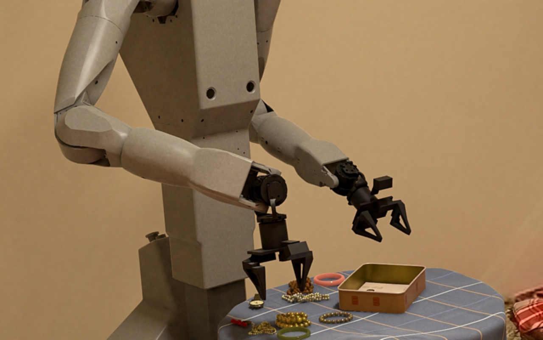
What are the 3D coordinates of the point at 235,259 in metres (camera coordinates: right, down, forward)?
(-0.093, 0.229, 2.967)

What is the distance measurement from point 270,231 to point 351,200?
0.543 meters

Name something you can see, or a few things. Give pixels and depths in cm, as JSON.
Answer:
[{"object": "pearl necklace", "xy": [310, 296], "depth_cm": 265.3}, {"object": "open tin box", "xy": [415, 277], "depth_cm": 260.5}, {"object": "small bead necklace", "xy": [266, 331], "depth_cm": 245.9}, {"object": "gold bead necklace", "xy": [298, 321], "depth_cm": 247.2}, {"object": "pink bangle", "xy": [325, 283], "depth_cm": 274.7}]

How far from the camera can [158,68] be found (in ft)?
9.491

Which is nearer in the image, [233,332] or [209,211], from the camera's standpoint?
[233,332]

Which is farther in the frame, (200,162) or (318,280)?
(318,280)

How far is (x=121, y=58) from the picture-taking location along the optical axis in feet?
9.921

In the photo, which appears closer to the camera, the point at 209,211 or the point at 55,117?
the point at 55,117

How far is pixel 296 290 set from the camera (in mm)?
2705

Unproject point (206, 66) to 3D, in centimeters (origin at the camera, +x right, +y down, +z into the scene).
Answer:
(-15.5, -24.7, 277.0)

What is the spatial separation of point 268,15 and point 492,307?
3.274 feet

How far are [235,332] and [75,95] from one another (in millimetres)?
617

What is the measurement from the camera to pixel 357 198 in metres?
2.856

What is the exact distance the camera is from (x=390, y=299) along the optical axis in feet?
8.272

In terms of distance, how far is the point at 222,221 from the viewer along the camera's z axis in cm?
292.8

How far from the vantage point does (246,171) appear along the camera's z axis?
237.8cm

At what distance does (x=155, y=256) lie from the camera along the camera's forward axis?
3.163m

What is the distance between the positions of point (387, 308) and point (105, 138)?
2.329 feet
